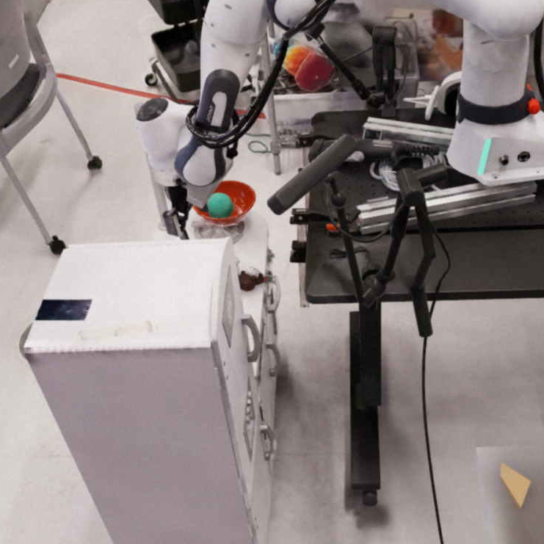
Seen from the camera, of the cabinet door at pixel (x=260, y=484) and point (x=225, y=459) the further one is the cabinet door at pixel (x=260, y=484).
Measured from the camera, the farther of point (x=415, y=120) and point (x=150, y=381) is point (x=415, y=120).
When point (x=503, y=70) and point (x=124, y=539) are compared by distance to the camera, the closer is point (x=503, y=70).
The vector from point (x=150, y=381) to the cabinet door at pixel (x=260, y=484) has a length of 0.54 meters.
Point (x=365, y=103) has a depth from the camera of 1.77 meters.
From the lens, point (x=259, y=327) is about 1.73 meters away.
